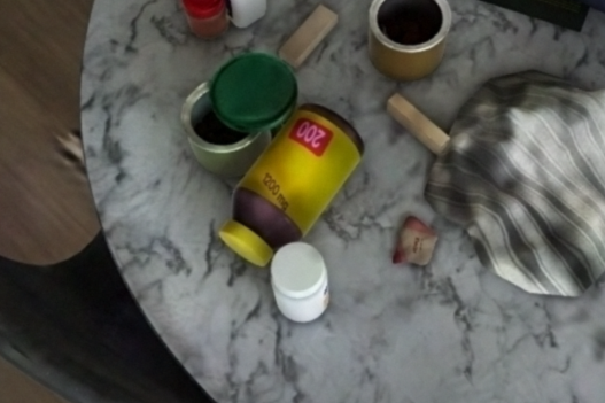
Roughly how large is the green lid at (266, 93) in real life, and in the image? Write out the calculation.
True size ≈ 8.9 cm
Opposite edges: (208, 93), (298, 93)
Size in the image = 298 - 208 = 90 px
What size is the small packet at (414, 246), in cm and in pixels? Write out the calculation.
True size ≈ 4.2 cm
Opposite edges: (410, 261), (423, 222)
Size in the image = √((423 - 410)² + (261 - 222)²) = 41 px
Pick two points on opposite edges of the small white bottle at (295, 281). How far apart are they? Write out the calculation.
True size ≈ 5.1 cm
Opposite edges: (270, 281), (328, 281)
Size in the image = 328 - 270 = 58 px
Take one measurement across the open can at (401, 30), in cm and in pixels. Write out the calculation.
True size ≈ 8.1 cm
Opposite edges: (368, 30), (447, 32)
Size in the image = √((447 - 368)² + (32 - 30)²) = 79 px
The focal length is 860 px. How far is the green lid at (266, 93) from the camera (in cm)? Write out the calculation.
Depth = focal length × true size / size in the image = 860 × 8.9 / 90 = 85.0 cm
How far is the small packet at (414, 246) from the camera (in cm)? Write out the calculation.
Depth = focal length × true size / size in the image = 860 × 4.2 / 41 = 88.1 cm
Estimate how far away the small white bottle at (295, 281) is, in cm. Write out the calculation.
Depth = focal length × true size / size in the image = 860 × 5.1 / 58 = 75.6 cm
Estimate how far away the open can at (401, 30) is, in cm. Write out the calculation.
Depth = focal length × true size / size in the image = 860 × 8.1 / 79 = 88.2 cm
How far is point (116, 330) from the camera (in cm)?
105.0
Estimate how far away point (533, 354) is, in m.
0.812
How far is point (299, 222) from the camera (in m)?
0.805
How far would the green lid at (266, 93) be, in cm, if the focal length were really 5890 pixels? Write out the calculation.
Depth = focal length × true size / size in the image = 5890 × 8.9 / 90 = 582.5 cm
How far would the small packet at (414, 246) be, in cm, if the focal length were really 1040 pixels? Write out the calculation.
Depth = focal length × true size / size in the image = 1040 × 4.2 / 41 = 106.5 cm
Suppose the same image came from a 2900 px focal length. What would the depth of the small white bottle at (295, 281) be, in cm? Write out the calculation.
Depth = focal length × true size / size in the image = 2900 × 5.1 / 58 = 255.0 cm
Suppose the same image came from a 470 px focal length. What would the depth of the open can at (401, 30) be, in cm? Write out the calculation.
Depth = focal length × true size / size in the image = 470 × 8.1 / 79 = 48.2 cm
